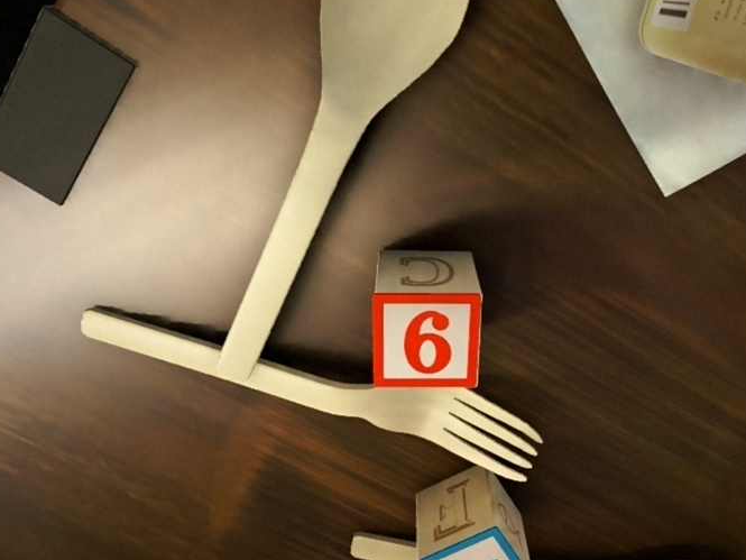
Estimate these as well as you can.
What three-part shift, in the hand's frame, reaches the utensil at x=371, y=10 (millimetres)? It needs 14 millimetres left, 82 millimetres up and 101 millimetres forward.
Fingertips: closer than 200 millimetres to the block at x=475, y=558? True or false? true
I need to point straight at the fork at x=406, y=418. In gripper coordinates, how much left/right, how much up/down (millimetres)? To line the gripper up with the fork at x=406, y=418 in its own frame, it should move 6 millimetres left and 48 millimetres down.
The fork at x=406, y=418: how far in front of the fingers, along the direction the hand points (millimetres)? That'd be 99 millimetres.
